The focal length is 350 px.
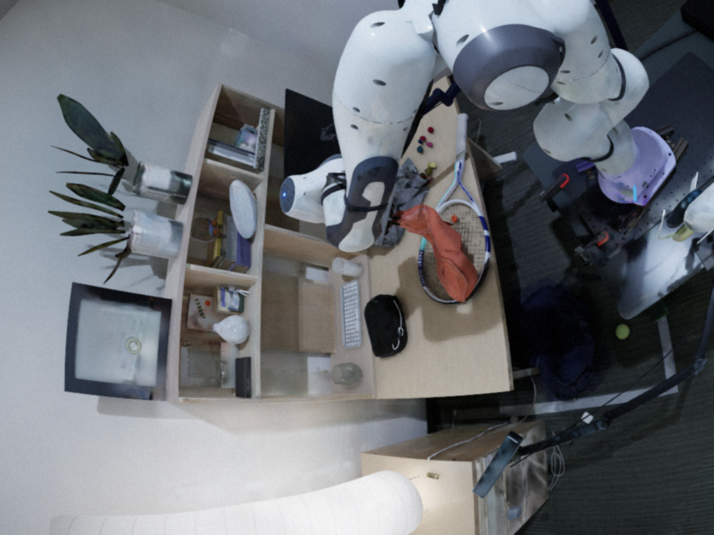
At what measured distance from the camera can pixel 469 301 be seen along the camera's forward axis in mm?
1040

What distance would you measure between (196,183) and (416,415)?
1.575 metres

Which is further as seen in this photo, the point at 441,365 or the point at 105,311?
the point at 441,365

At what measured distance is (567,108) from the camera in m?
0.449

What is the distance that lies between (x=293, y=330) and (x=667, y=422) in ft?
5.452

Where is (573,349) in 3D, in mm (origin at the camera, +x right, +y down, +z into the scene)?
(911, 345, 1239)

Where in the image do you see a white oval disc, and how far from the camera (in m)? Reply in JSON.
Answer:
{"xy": [245, 198], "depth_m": 1.179}

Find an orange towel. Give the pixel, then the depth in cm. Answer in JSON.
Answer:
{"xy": [431, 228], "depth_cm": 89.6}

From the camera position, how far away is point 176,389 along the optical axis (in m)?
0.817

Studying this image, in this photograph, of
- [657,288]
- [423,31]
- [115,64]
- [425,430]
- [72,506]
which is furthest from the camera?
[425,430]

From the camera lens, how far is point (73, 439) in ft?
2.486

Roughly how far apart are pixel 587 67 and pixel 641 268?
0.595m

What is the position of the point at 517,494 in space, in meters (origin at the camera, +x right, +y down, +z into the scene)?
(0.617, 0.877, 1.039)

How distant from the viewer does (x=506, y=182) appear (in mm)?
1796

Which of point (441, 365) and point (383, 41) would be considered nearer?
point (383, 41)

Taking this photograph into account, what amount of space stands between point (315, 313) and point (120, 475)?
1.019 meters

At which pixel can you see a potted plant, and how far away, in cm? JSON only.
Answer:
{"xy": [116, 154], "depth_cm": 91.8}

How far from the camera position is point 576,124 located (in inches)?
17.61

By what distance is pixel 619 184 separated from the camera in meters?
0.607

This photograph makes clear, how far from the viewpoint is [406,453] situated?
3.996 ft

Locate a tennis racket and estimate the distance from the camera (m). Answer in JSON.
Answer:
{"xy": [463, 135], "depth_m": 1.129}

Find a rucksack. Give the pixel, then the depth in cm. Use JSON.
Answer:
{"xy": [562, 324], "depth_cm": 131.4}
